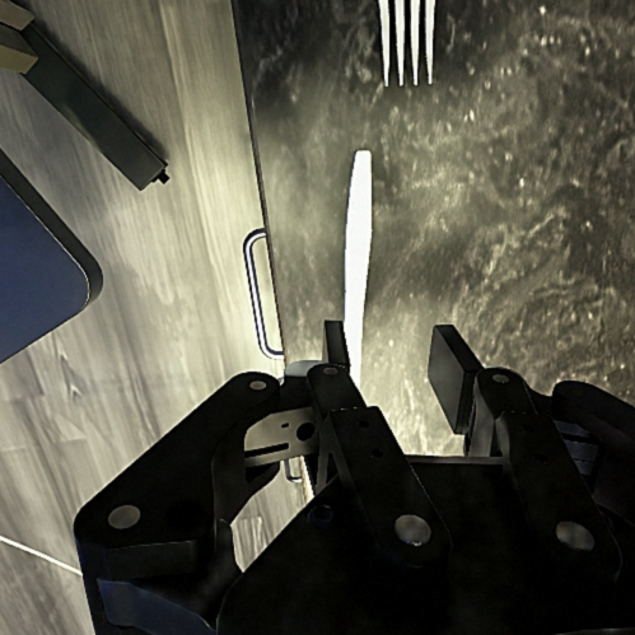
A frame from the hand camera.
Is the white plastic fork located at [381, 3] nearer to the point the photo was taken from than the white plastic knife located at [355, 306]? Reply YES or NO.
YES

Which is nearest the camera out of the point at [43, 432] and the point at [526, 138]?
The point at [526, 138]

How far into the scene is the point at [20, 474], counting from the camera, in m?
1.217 m

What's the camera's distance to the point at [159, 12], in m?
0.885 m

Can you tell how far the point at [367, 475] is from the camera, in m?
0.082 m

